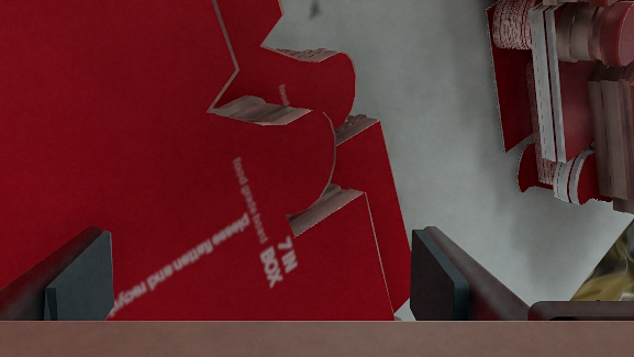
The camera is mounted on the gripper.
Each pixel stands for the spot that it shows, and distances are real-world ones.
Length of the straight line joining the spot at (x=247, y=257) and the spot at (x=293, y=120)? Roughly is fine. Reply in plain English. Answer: Best guess: 5 cm.
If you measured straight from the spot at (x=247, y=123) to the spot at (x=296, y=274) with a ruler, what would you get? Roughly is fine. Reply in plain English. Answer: It comes to 7 cm.
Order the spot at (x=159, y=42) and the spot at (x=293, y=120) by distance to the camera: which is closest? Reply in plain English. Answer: Should be the spot at (x=159, y=42).
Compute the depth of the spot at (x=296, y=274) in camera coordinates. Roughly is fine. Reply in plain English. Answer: Somewhere near 26 cm.
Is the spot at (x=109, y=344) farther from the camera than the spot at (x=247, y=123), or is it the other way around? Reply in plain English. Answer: The spot at (x=247, y=123) is further.
